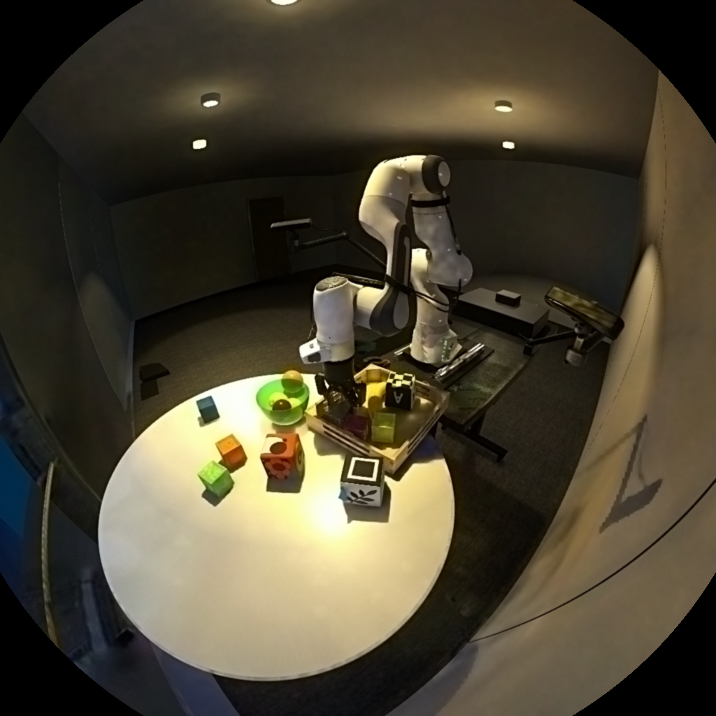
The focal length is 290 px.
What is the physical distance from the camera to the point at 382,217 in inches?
22.95

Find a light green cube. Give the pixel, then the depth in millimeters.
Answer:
[379, 425], 683 millimeters

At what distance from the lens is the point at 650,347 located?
2.561 feet

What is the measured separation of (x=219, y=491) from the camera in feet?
1.80

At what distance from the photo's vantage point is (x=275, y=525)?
0.50 meters

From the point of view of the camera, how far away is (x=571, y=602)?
348mm

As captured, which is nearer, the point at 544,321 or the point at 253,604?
the point at 253,604

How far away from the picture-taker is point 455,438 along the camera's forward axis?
2092 millimetres

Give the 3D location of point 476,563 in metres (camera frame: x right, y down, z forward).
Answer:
(0.653, 1.130, 1.207)

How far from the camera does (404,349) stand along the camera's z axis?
1.13 meters

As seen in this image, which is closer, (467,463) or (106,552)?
(106,552)

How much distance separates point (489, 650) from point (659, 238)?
209.2 cm

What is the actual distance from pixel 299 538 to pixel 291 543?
2.1 cm

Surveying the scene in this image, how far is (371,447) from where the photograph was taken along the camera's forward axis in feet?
2.04

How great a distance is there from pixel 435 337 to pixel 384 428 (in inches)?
16.95

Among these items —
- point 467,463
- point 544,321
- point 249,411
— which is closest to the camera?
point 249,411

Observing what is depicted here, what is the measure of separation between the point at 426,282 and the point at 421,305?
0.08m

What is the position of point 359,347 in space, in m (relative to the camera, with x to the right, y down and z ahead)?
(0.004, -0.027, 0.709)
